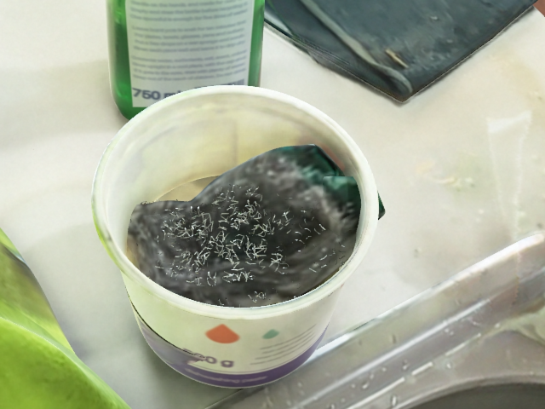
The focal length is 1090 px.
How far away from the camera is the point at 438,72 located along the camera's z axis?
1.968 ft

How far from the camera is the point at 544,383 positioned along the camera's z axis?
19.68 inches

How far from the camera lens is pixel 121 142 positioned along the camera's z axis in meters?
0.456

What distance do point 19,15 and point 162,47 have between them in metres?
0.123

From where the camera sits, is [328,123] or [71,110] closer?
[328,123]

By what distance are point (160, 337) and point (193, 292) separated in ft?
0.077

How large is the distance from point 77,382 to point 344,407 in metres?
0.132

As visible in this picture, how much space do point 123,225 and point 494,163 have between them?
0.203 meters

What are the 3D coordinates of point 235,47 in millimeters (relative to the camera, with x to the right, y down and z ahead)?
(-18, -77, 535)

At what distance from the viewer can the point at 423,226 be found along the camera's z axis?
54.2 centimetres

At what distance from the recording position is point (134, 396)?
0.479 m

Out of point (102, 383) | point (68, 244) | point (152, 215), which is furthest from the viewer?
point (68, 244)

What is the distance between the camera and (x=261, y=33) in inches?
21.35

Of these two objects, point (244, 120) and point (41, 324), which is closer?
point (41, 324)

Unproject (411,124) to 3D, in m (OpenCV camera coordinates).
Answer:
(0.074, -0.042, 0.579)

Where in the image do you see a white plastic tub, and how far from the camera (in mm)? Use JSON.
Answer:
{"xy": [287, 332], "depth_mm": 441}

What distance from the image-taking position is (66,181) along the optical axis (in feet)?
1.786

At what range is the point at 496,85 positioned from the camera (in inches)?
23.60
